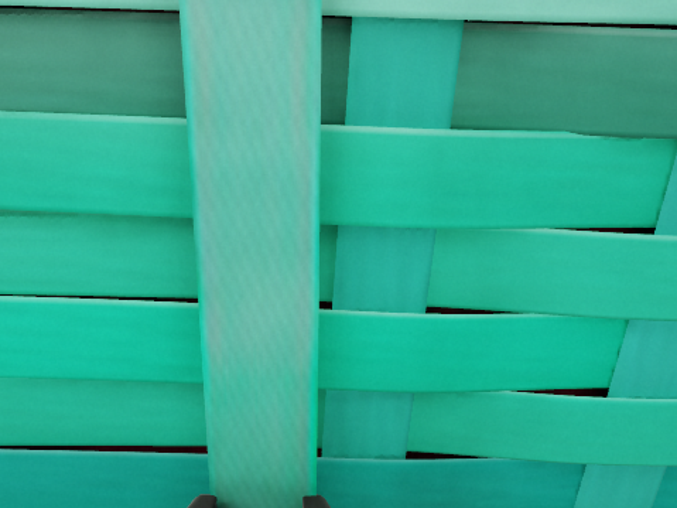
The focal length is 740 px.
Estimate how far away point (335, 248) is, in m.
0.124
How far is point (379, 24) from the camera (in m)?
0.106
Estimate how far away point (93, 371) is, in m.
0.132
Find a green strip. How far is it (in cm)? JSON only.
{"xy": [259, 504], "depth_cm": 11.0}
